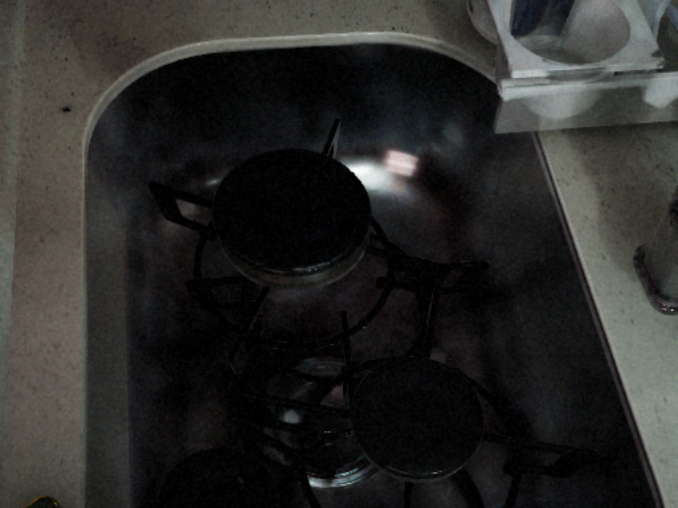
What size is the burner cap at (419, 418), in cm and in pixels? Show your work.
Actual size ≈ 7.5 cm
Edges: (351, 418), (484, 418)
Apparent size = 484 - 351 = 133 px
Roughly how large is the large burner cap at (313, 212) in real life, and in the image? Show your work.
Actual size ≈ 10.1 cm
Edges: (211, 212), (372, 212)
Apparent size = 372 - 211 = 161 px
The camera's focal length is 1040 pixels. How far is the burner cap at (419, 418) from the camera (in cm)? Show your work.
Distance from the camera = focal length × actual size / apparent size = 1040 × 7.5 / 133 = 58.6 cm
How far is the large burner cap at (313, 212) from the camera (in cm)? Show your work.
Distance from the camera = focal length × actual size / apparent size = 1040 × 10.1 / 161 = 65.2 cm
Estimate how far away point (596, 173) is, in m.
0.661
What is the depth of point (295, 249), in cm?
64.1
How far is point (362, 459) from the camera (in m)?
0.692
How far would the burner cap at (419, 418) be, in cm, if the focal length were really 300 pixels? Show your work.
Distance from the camera = focal length × actual size / apparent size = 300 × 7.5 / 133 = 16.9 cm
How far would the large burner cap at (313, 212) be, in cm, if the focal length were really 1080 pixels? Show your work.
Distance from the camera = focal length × actual size / apparent size = 1080 × 10.1 / 161 = 67.8 cm
